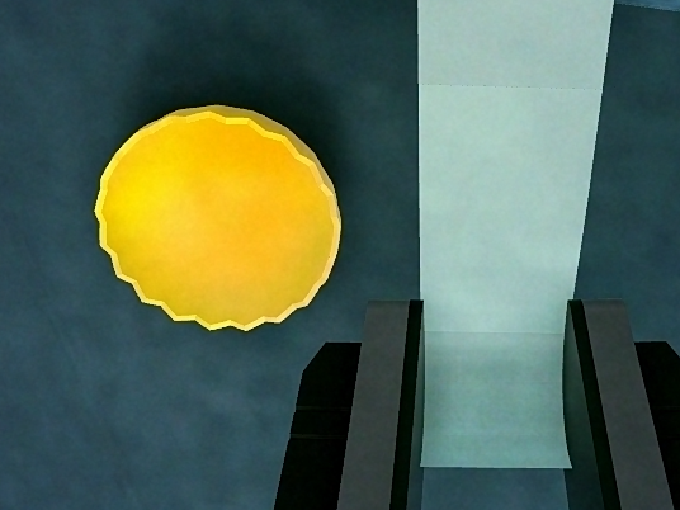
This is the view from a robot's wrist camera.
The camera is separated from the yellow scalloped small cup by 0.207 meters.
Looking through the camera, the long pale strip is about 0.105 meters away.
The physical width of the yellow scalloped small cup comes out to 0.047 meters.
